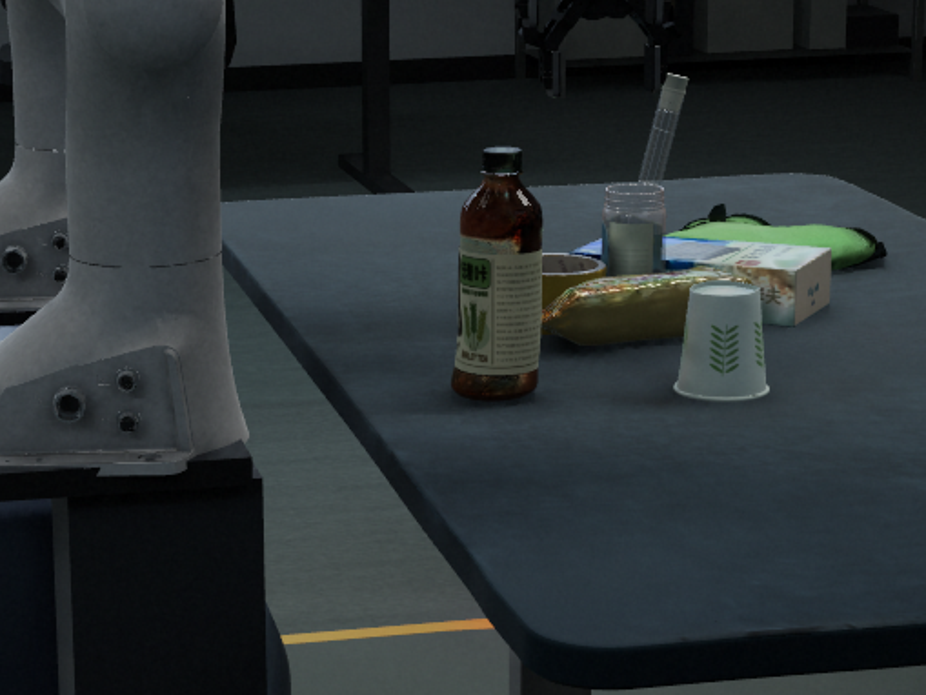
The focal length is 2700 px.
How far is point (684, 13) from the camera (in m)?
2.217
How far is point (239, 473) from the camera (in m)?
1.911
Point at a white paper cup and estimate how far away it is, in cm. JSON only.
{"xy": [719, 339], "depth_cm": 209.5}
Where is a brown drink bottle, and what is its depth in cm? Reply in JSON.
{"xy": [488, 257], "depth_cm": 208.1}
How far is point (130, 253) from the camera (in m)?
1.894
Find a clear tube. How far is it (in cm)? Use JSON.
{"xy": [648, 184], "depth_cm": 233.9}
